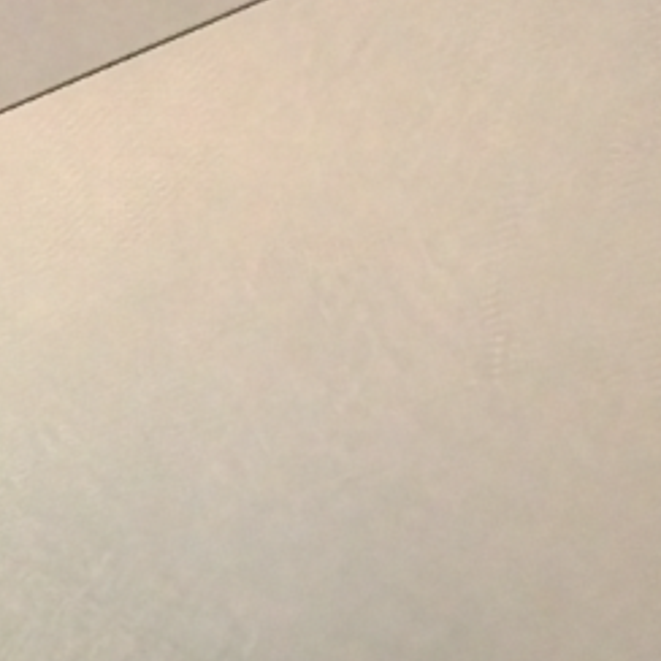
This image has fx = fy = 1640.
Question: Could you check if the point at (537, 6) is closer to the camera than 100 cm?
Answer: yes

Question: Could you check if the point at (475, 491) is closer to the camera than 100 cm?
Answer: yes

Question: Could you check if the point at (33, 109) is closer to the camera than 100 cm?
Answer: yes

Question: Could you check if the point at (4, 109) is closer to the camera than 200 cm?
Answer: yes

